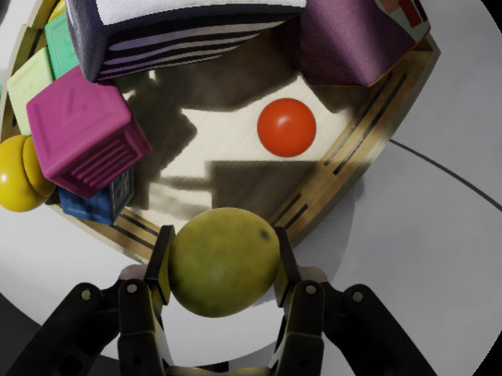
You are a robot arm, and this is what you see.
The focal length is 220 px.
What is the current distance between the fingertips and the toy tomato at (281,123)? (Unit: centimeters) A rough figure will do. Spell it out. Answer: Eight centimetres.
